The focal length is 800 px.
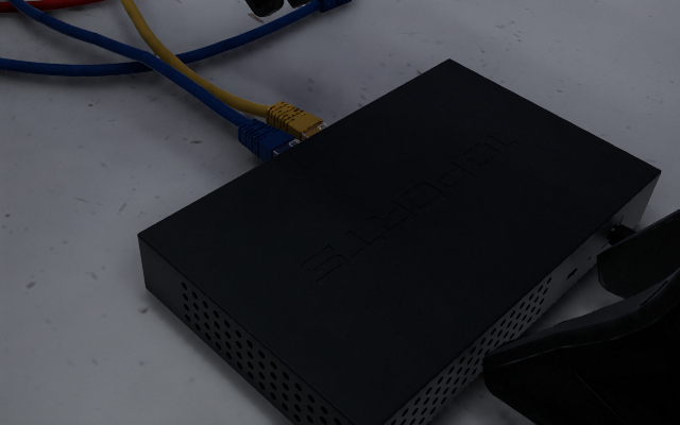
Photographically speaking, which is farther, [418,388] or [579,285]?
[579,285]

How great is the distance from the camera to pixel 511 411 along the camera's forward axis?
9.47 inches

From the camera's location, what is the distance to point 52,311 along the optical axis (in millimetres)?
258

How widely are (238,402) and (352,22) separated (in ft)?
0.757

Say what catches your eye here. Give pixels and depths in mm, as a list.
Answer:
- black flat rectangular box [415, 201]: 269 mm
- blue ethernet cable [63, 68]: 346 mm

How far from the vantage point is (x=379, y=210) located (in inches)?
10.40

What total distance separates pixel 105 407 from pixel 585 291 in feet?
0.538

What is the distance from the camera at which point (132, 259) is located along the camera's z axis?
0.277 m

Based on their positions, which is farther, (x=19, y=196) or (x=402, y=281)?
(x=19, y=196)

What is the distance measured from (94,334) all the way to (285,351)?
0.071 metres

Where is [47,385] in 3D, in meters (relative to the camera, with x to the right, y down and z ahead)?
(-0.087, 0.052, 0.237)

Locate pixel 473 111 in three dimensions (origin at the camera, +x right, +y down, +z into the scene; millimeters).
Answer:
(52, -39, 310)

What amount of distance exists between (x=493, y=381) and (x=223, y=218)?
98 millimetres

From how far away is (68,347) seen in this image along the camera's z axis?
0.813ft

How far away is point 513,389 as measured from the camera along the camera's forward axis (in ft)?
0.741

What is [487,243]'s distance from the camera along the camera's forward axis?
0.839ft

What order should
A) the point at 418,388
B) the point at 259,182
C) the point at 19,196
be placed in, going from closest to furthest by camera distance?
1. the point at 418,388
2. the point at 259,182
3. the point at 19,196

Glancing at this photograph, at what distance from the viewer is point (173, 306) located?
256mm
